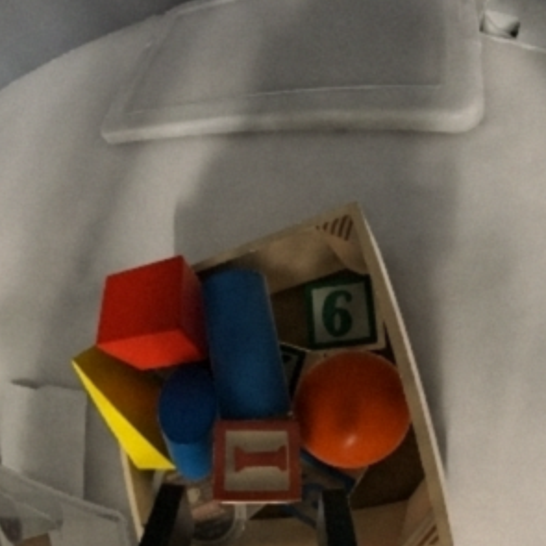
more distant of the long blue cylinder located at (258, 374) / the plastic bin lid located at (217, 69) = plastic bin lid
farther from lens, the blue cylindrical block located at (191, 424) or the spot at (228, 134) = spot at (228, 134)
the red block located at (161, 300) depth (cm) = 13.3
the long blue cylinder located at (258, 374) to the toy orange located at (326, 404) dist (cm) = 2.7
